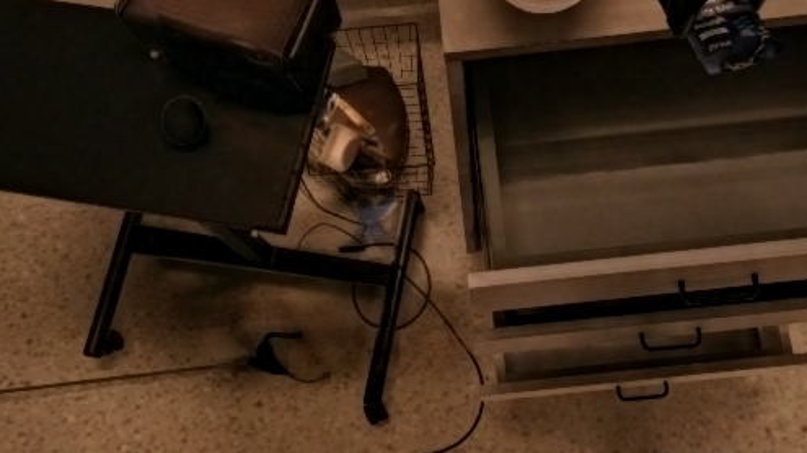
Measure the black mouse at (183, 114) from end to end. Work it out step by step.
Physical span ≈ 6.7 cm
Edge pixels: (183, 96), (183, 145)
Span in the image = 145 - 96 = 49 px
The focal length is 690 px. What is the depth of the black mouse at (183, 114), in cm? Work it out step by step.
Depth = focal length * physical span / span in the image = 690 * 6.7 / 49 = 94.3 cm
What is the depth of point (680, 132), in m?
0.925
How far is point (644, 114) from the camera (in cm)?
93.3
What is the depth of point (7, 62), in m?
1.009
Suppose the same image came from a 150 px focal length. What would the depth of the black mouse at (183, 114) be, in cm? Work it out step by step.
Depth = focal length * physical span / span in the image = 150 * 6.7 / 49 = 20.5 cm
